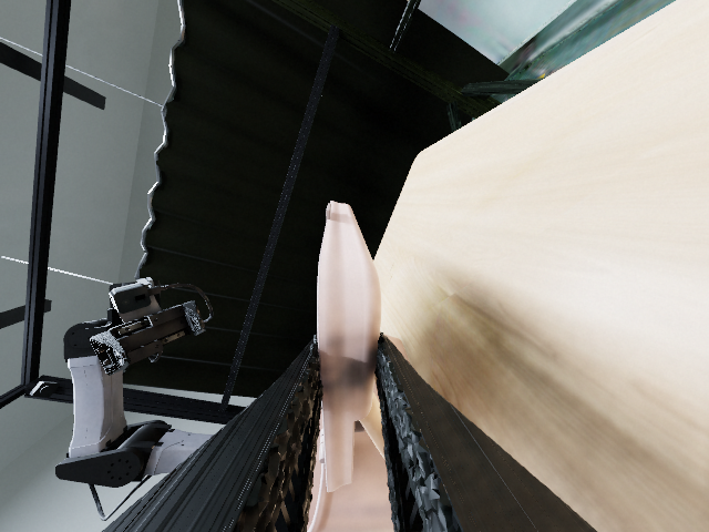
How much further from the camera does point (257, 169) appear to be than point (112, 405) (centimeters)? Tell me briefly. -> I'd say 91.9 cm.
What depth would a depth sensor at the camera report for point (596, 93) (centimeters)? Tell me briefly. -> I'd say 17.7 cm.
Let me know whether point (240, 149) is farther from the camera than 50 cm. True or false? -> true
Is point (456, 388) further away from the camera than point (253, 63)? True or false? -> false
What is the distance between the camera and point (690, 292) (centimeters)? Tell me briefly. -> About 10.5 cm.
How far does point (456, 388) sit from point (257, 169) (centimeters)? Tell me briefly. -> It comes to 152.7 cm.
